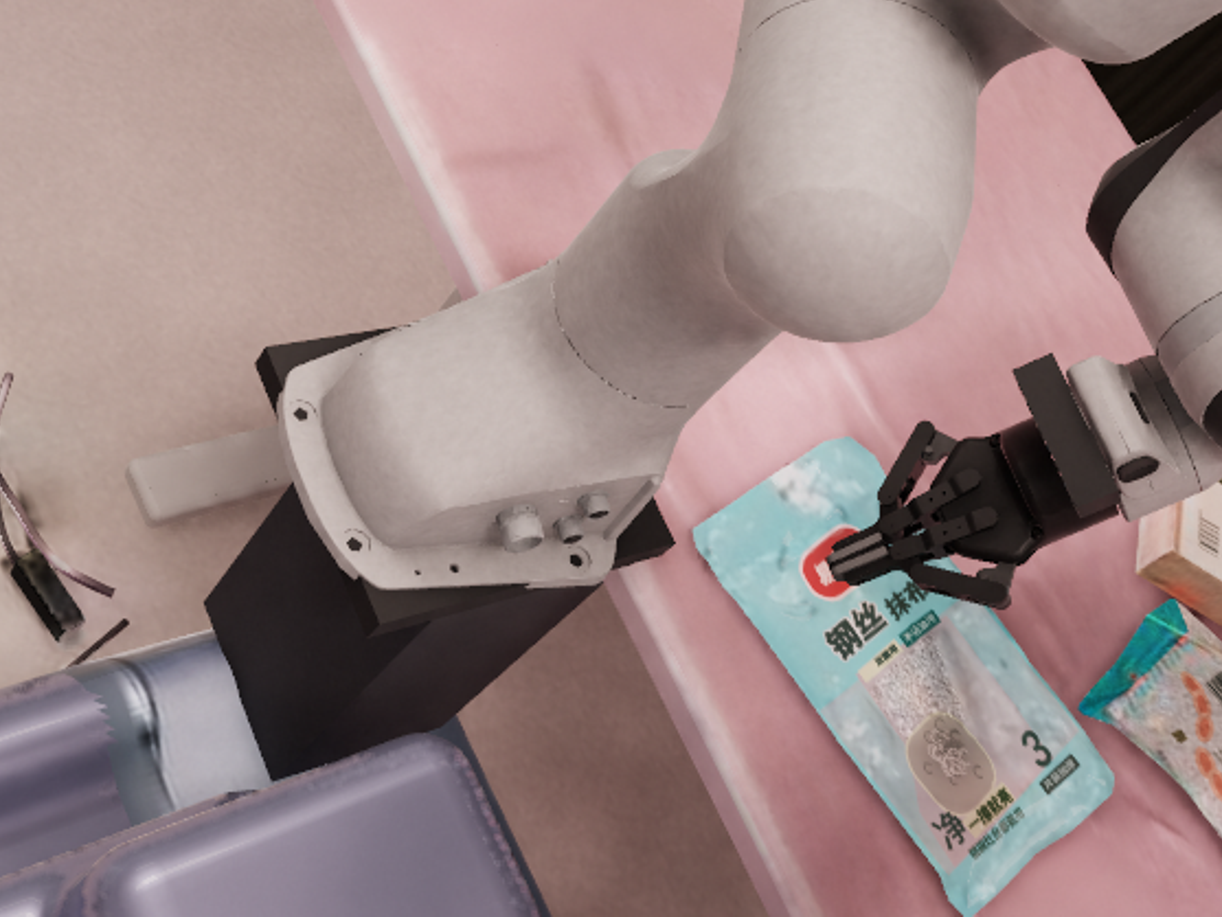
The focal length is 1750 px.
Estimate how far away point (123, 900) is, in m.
0.77
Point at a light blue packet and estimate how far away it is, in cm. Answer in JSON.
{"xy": [869, 650], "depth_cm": 107.5}
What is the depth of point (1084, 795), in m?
1.10
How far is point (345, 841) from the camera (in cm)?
82.6
